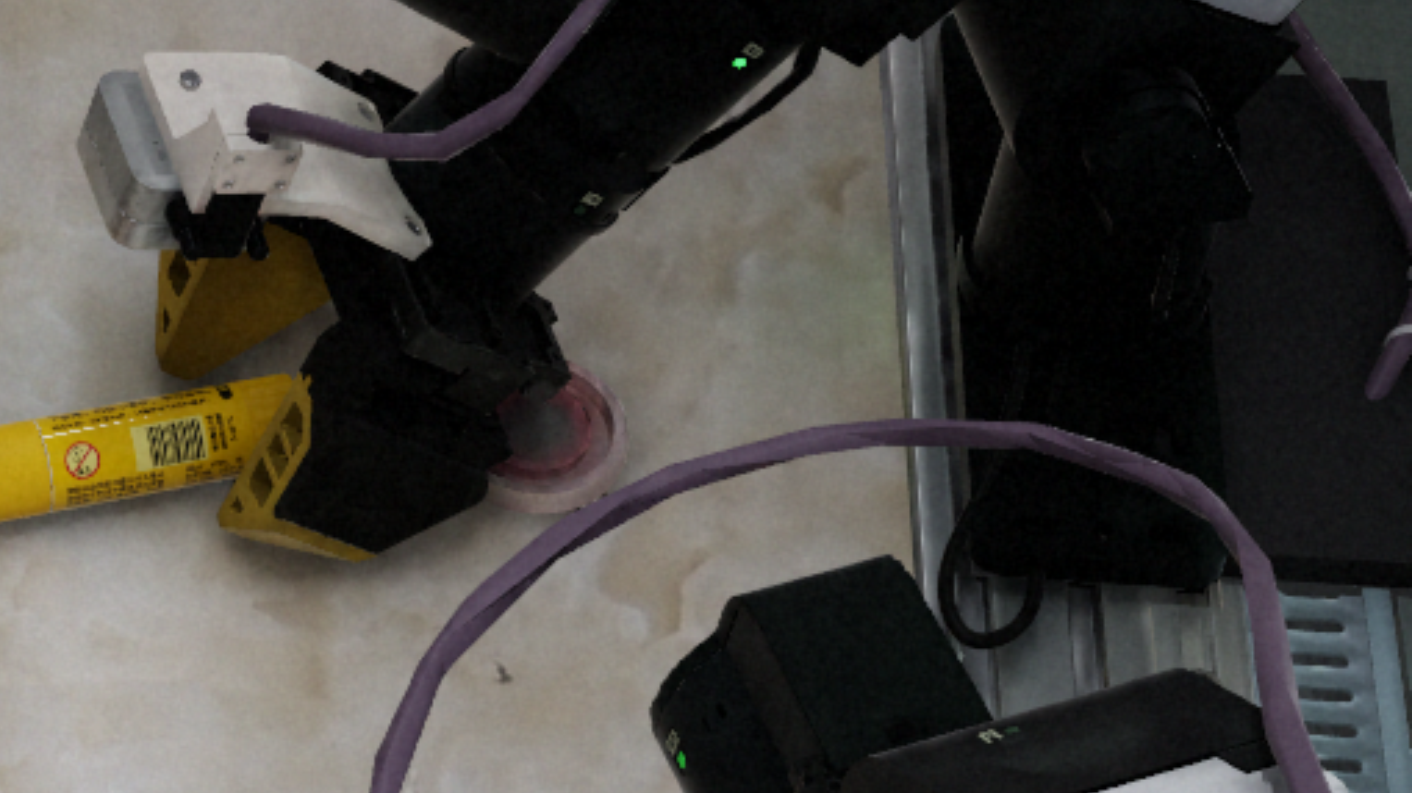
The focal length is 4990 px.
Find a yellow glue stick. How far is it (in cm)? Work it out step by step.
Position in the image: (178, 439)
Opposite edges: (161, 394), (178, 487)
Apparent span = √((178 - 161)² + (487 - 394)²) = 95 px
True span ≈ 2.5 cm
Distance = focal length × true span / apparent span = 4990 × 2.5 / 95 = 131.3 cm
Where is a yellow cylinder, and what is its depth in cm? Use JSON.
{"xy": [6, 458], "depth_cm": 131.6}
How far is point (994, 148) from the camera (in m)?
1.414
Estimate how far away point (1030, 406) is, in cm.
136.4
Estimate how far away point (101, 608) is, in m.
1.323
